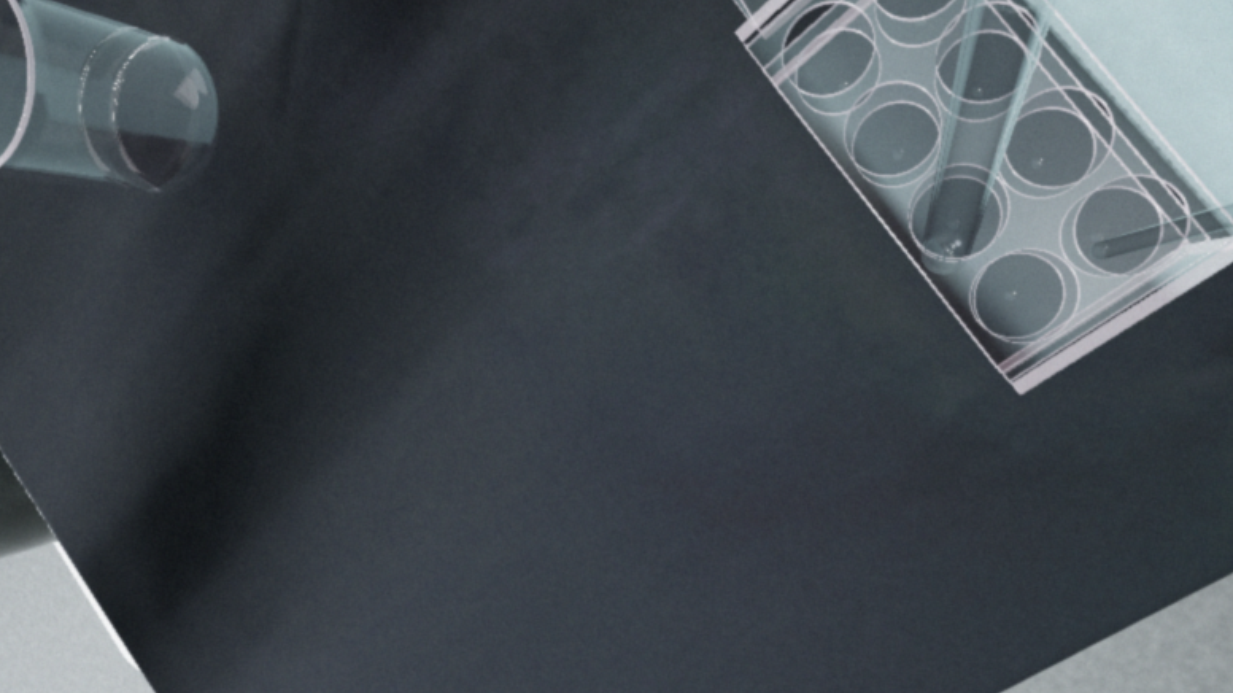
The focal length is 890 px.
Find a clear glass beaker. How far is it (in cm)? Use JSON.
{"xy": [37, 75], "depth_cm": 37.9}
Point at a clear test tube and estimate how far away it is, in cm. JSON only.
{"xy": [1006, 34], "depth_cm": 19.1}
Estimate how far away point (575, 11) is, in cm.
40.2
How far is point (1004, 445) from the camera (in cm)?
35.9
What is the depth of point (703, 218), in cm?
39.3
